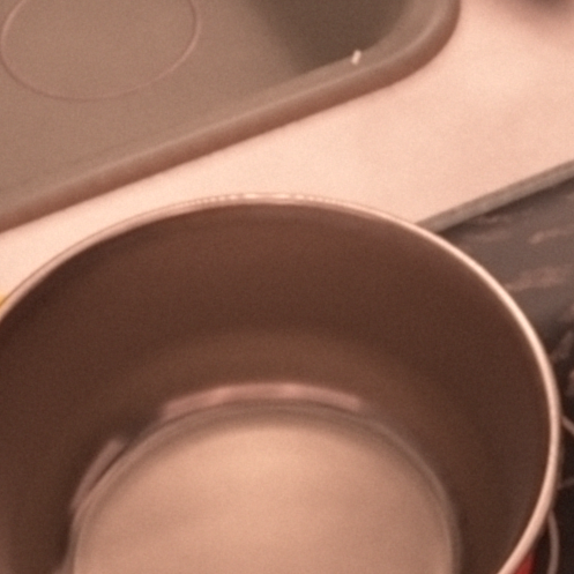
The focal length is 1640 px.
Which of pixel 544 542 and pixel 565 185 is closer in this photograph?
pixel 544 542

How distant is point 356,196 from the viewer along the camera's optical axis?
42.8 centimetres

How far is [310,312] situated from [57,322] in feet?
0.184

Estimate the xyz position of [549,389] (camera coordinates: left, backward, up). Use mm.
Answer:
(-48, -302, -19)

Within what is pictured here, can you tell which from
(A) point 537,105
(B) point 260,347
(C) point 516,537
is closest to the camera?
(C) point 516,537

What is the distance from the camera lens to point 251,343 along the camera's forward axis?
1.193ft

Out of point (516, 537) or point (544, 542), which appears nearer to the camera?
point (516, 537)

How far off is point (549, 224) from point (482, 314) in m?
0.092

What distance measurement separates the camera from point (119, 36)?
55.5 centimetres

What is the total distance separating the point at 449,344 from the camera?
0.338 metres

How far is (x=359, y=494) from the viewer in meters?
0.351

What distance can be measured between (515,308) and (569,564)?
2.50 inches

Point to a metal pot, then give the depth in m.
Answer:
[126,484], 0.357 m

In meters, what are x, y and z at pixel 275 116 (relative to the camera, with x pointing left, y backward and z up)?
(0.003, -0.445, 0.046)

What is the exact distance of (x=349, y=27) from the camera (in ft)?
1.676

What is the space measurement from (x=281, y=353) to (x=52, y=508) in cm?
6.1

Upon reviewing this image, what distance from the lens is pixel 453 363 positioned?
13.38 inches

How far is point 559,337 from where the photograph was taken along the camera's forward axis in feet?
1.264
